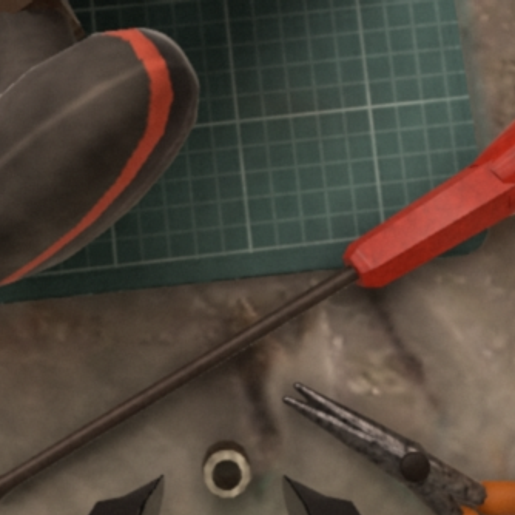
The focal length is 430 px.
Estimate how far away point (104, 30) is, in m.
0.175
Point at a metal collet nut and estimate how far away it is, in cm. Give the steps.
Location: (242, 481)
Edges: (201, 468), (250, 468)
Size in pixels = 250 − 201 = 49 px
Actual size ≈ 1.7 cm
Distance = focal length × actual size ÷ size in pixels = 430 × 1.7 ÷ 49 = 14.9 cm
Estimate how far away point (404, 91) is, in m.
0.173
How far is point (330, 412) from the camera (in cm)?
15.8
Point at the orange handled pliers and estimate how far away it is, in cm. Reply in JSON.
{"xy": [427, 478], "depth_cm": 15.3}
